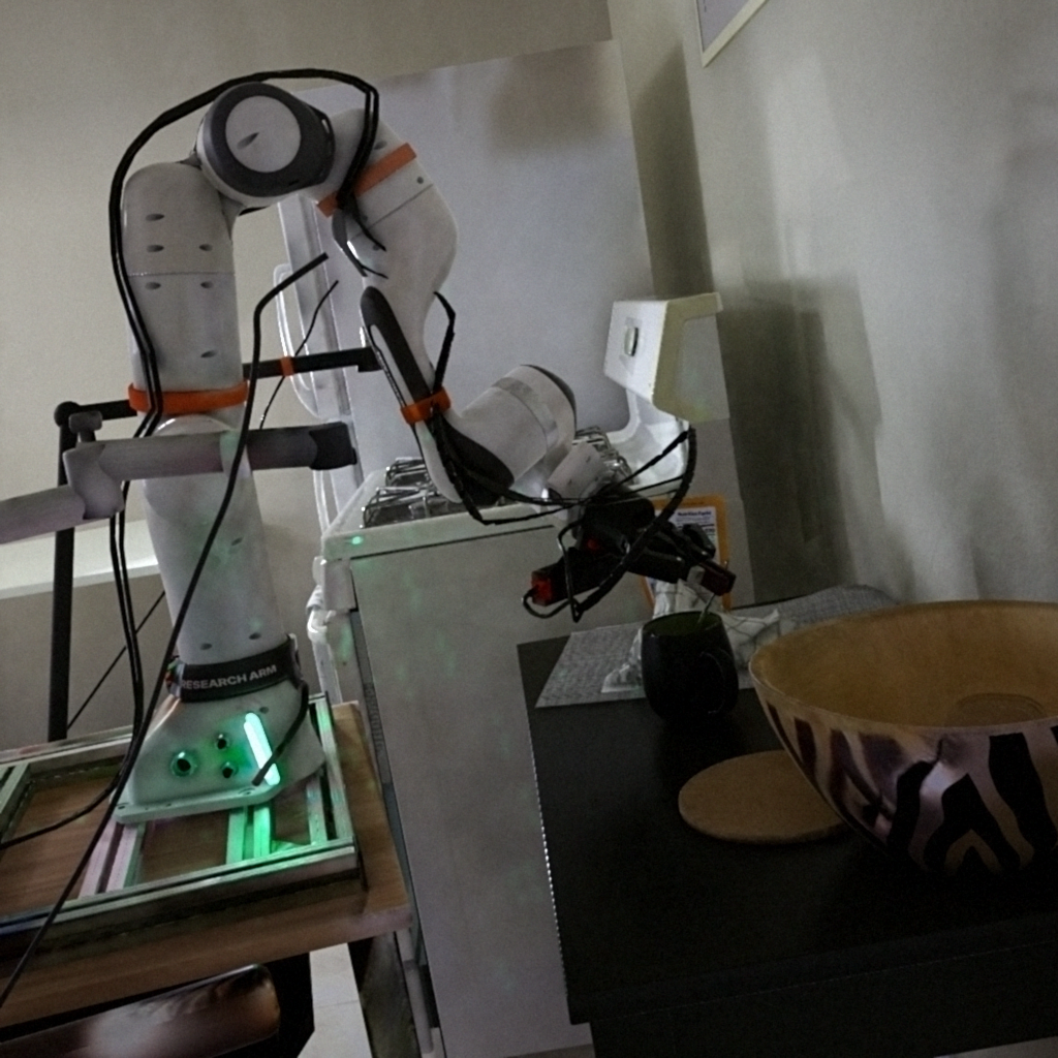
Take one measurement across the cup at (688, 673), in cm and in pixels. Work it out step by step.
Actual size ~ 13.3 cm
Endpoints: (680, 611), (696, 726)
Size in pixels = sqrt((696 - 680)**2 + (726 - 611)**2) = 116 px
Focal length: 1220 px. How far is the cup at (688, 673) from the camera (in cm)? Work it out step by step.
Depth = focal length * actual size / size in pixels = 1220 * 13.3 / 116 = 139.9 cm
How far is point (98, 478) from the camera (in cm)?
75.5
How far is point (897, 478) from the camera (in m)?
1.537
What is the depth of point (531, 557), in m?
1.849
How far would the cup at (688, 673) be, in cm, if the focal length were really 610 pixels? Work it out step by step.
Depth = focal length * actual size / size in pixels = 610 * 13.3 / 116 = 69.9 cm
